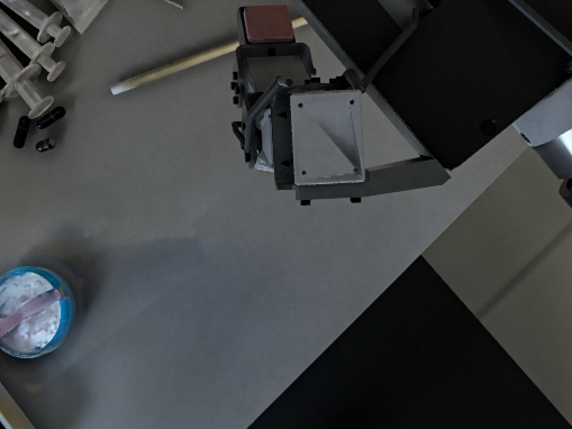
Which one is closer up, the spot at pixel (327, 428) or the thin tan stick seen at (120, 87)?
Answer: the thin tan stick seen at (120, 87)
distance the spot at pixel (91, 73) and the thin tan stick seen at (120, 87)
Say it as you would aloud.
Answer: twenty-five millimetres
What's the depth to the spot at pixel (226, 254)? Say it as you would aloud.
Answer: four hundred forty-two millimetres
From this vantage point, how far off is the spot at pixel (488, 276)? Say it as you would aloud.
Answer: one thousand one hundred fifty-five millimetres
